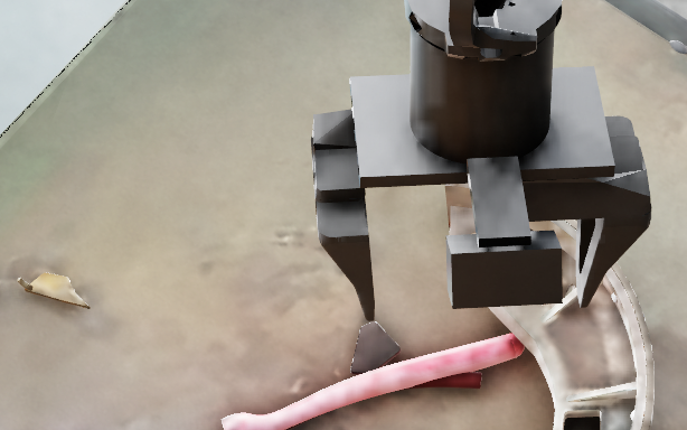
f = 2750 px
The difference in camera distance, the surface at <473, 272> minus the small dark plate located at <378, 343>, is -28.0 centimeters.
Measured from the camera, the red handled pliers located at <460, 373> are 131.1 centimeters away.
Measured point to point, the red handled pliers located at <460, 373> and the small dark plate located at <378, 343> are 4.3 centimeters apart.
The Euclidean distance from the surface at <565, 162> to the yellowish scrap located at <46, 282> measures 34.2 centimeters.
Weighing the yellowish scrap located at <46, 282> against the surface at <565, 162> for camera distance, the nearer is the surface at <565, 162>.
